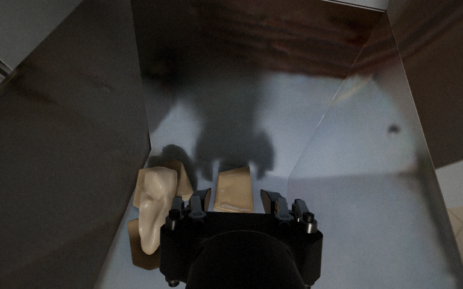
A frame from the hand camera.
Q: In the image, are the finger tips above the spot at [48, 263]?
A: Yes
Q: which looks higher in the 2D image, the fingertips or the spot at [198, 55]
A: The spot at [198, 55]
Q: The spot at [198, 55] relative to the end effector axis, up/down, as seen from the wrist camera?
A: 0.166 meters up
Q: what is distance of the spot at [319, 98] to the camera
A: Approx. 0.254 meters
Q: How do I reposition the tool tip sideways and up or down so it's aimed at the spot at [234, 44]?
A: 0.001 meters left, then 0.179 meters up
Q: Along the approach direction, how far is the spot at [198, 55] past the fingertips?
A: Approx. 0.035 meters
